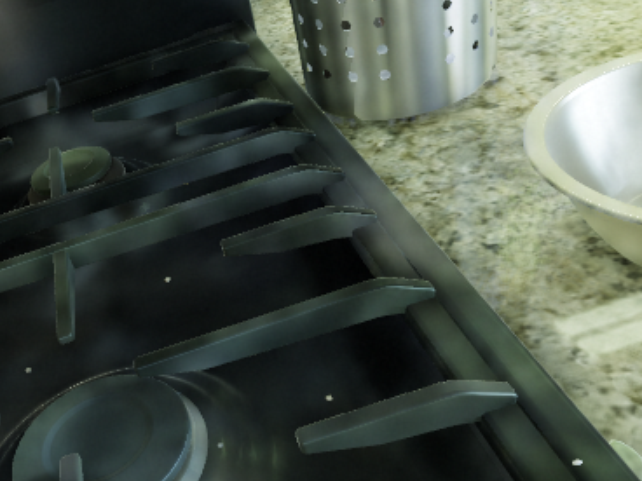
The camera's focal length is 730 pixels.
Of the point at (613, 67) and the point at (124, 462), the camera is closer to the point at (124, 462).
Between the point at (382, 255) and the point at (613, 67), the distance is 5.3 inches.
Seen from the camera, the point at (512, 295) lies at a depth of 12.2 inches.
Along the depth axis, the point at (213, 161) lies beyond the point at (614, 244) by 3.6 inches.
